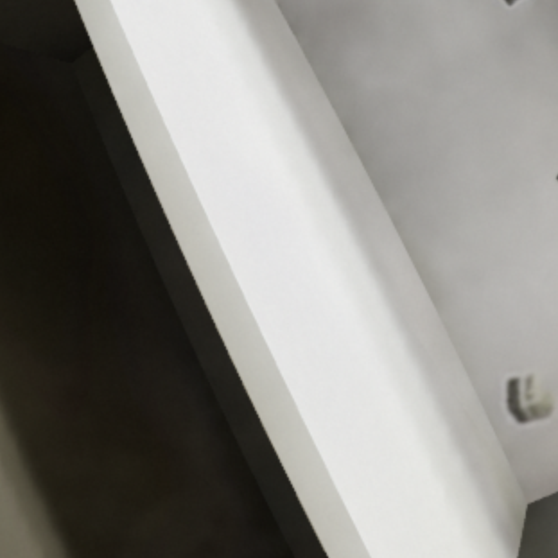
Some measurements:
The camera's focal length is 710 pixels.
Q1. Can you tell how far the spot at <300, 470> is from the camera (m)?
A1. 0.255 metres

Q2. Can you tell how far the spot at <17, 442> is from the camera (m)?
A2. 0.387 metres

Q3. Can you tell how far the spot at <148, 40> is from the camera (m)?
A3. 0.290 metres

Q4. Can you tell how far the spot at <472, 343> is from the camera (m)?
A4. 0.512 metres

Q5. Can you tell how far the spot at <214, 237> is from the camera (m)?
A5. 0.263 metres

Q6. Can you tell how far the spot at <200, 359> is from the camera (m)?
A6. 0.597 metres

